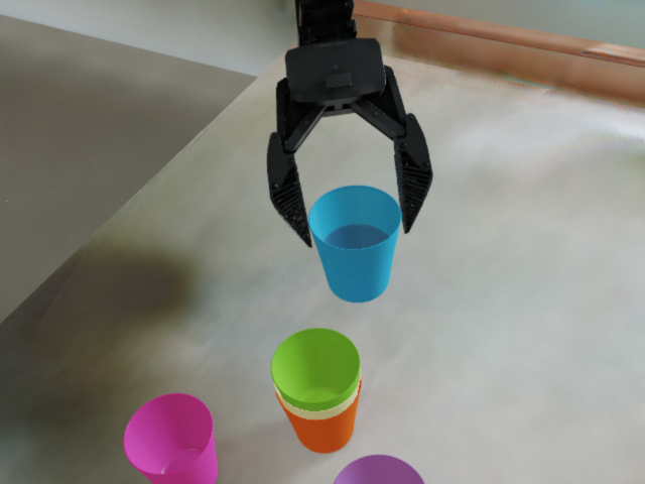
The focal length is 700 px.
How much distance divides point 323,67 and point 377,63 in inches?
1.76

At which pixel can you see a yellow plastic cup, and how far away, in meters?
(324, 415), 0.604 meters

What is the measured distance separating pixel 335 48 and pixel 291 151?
0.091 metres

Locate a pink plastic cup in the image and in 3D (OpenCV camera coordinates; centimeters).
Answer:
[169,428], at (-14.5, 17.6, 66.4)

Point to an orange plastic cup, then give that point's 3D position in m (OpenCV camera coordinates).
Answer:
[326, 440], at (0.003, 0.182, 0.645)

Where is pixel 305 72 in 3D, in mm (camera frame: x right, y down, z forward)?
(-14, -138, 571)

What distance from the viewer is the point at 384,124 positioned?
583 millimetres

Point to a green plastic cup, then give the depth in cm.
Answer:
(297, 370), 66.4 cm

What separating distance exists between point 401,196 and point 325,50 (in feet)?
0.442

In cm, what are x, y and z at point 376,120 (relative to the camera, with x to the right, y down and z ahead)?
(4.5, -10.2, 59.1)

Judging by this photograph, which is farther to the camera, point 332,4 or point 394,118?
point 394,118

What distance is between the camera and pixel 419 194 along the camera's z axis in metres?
0.585

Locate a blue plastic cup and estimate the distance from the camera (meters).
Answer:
(345,237), 0.632 meters

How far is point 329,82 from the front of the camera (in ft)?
1.866

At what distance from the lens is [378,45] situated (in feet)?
1.885

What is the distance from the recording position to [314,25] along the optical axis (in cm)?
57.5

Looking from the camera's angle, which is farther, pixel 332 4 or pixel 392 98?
pixel 392 98

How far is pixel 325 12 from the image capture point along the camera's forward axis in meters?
0.554

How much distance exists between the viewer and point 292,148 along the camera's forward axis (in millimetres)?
580

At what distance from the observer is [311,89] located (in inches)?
22.46

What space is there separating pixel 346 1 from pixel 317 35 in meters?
0.059
